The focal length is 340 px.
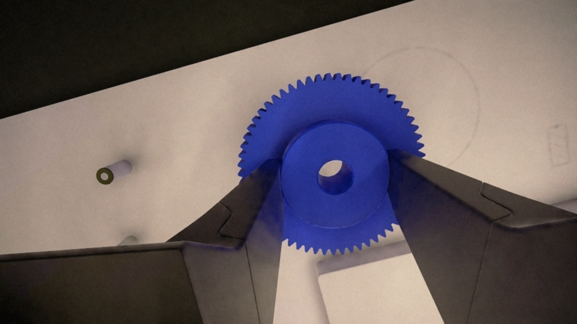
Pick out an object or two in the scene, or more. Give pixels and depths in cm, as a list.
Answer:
- large blue gear [344, 106]: 10.8 cm

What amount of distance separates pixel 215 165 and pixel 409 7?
11.6 centimetres

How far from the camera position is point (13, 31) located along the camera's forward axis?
162 mm

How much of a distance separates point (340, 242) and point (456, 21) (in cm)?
11.3

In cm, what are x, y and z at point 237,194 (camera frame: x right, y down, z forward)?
(-1.2, 0.8, 8.0)

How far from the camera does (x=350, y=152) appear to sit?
0.10 meters

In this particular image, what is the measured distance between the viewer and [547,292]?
0.159 ft

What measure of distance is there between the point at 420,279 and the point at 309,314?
0.06 metres

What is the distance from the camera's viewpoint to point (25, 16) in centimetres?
16.0

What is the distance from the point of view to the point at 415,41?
15.4cm

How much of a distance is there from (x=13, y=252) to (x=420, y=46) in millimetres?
228

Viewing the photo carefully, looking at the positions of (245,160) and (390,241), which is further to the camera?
(390,241)

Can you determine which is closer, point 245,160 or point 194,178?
point 245,160

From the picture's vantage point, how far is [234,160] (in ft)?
0.55

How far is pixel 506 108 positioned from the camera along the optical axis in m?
0.16

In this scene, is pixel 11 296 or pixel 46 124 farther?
pixel 46 124

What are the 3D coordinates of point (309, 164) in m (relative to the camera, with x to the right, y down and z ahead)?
(0.006, 0.001, 0.101)

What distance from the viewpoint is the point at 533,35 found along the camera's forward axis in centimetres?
15.3
